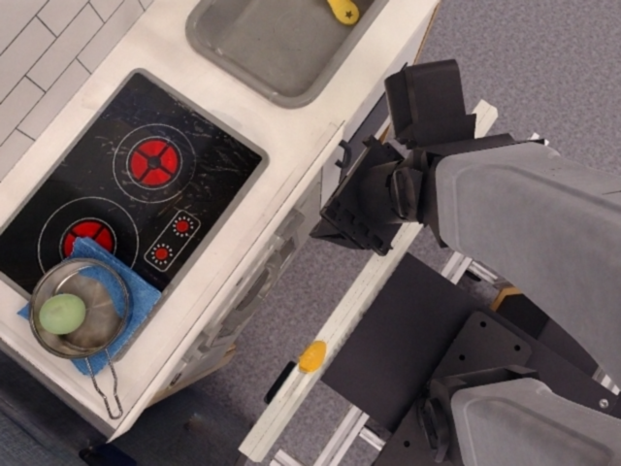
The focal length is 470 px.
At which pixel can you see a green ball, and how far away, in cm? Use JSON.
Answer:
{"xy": [58, 318], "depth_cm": 44.9}

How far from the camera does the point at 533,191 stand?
0.640 ft

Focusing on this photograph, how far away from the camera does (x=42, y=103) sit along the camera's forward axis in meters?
0.51

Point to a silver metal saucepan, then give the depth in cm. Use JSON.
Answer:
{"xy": [94, 328], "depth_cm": 48.8}

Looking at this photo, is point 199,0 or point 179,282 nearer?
point 179,282

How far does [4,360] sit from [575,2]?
1509mm

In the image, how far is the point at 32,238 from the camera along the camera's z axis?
0.51 metres

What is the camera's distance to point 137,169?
525 millimetres

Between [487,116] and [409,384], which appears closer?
[409,384]

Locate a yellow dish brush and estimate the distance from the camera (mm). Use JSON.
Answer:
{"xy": [337, 9], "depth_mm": 626}

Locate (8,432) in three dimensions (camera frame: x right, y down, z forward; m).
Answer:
(-0.326, 0.215, 0.510)

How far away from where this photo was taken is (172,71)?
549 mm

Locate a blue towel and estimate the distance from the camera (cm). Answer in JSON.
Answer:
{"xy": [144, 303], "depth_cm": 49.1}

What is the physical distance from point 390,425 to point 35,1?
525 mm

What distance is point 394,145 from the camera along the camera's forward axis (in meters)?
1.20

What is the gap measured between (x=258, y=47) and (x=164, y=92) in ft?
0.51

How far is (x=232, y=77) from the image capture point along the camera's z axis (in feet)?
1.79

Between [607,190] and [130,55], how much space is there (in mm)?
531

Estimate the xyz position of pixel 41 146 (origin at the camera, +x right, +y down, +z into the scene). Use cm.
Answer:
(-30.5, -9.8, 53.5)

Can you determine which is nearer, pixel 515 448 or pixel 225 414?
pixel 515 448

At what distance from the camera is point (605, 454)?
0.19m
